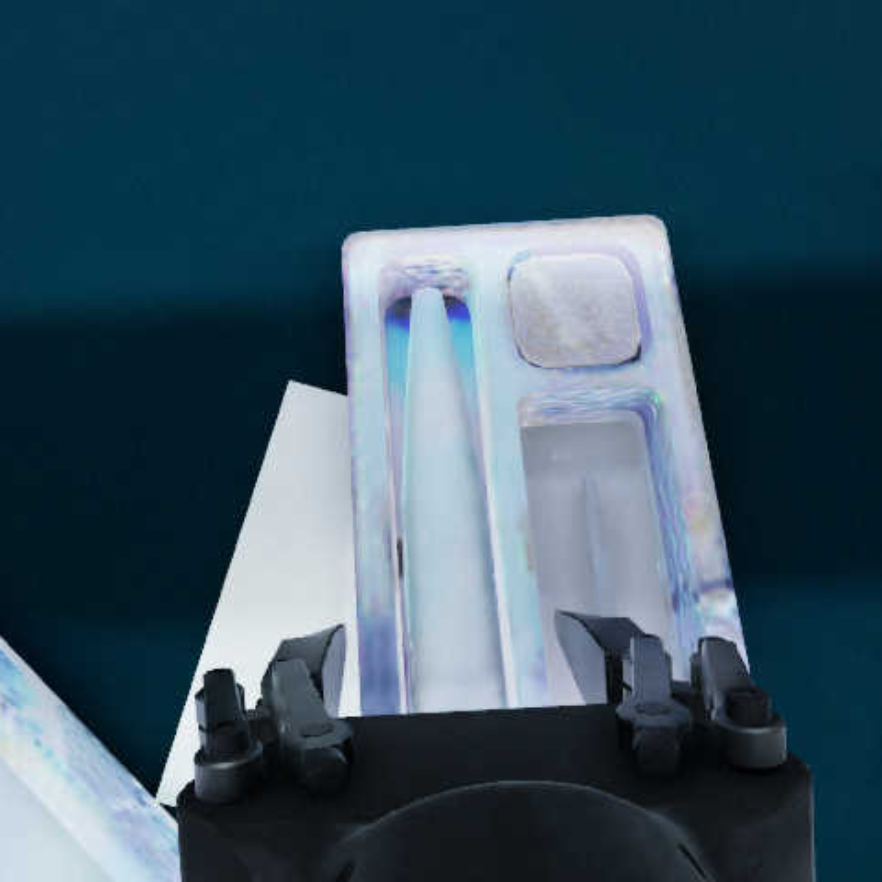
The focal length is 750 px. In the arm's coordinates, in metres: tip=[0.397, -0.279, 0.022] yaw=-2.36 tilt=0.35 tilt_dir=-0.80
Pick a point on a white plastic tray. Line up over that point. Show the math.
White plastic tray: at (418, 329)
Spot straight below the gripper: (448, 629)
Offset right in the picture ≈ -0.003 m
Offset up in the picture ≈ 0.095 m
Picture right, in the arm's axes = (cos(yaw), sin(yaw)) = (cos(-2.36), sin(-2.36)) = (-0.710, -0.704)
Picture up, in the arm's axes = (-sin(yaw), cos(yaw)) = (0.704, -0.710)
Move = offset right × picture right + offset up × picture up = -0.003 × (-0.710, -0.704) + 0.095 × (0.704, -0.710) = (0.069, -0.065) m
Goal = tip + move = (0.397, -0.279) + (0.069, -0.065) = (0.466, -0.344) m
Distance to move = √(0.069² + (-0.065)²) = 0.095 m
Lined up already (within 0.02 m)? 0.095 ≥ 0.02, so no
